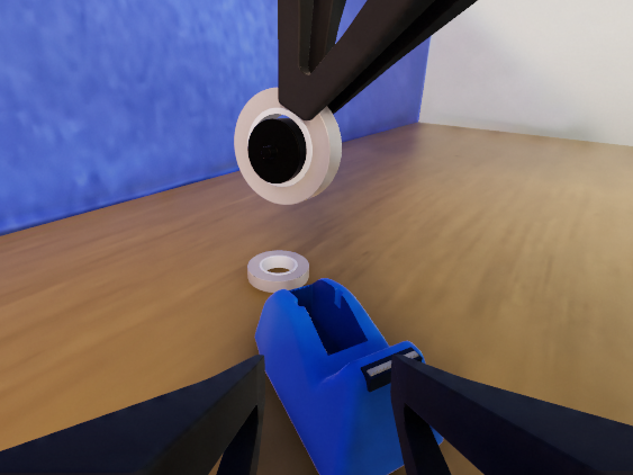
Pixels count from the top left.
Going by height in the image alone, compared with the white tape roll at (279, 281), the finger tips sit lower.
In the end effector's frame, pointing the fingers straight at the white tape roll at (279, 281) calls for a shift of 27 mm left and 27 mm down.
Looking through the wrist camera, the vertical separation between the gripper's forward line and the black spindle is 62 mm up.
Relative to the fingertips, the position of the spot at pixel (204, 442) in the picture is lower.
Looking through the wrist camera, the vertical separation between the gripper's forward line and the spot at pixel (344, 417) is 36 mm down.
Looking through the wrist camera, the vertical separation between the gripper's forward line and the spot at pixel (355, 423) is 38 mm down.
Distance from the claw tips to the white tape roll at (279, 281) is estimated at 165 mm.
